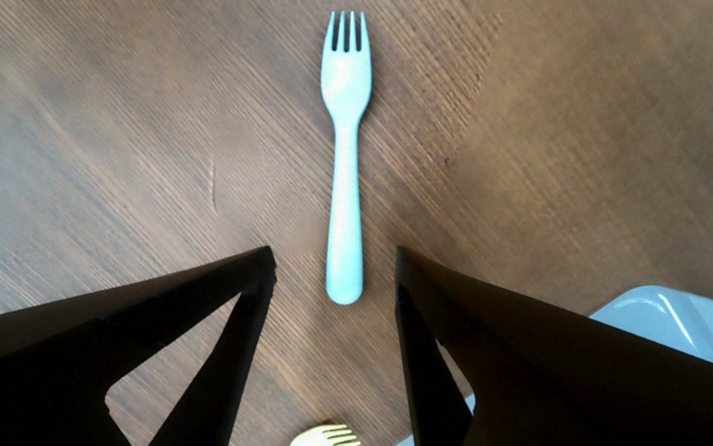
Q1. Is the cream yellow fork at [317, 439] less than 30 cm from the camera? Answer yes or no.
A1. Yes

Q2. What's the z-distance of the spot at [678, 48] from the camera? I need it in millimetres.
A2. 132 mm.

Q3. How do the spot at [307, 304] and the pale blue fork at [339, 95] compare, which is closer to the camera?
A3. The pale blue fork at [339, 95] is in front.

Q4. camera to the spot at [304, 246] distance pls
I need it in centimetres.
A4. The camera is 15.1 cm from the spot at [304, 246].

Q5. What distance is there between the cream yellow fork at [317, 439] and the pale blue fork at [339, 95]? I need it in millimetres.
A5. Best guess: 214 mm.

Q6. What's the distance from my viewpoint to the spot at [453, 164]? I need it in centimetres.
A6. 14.2 cm from the camera.

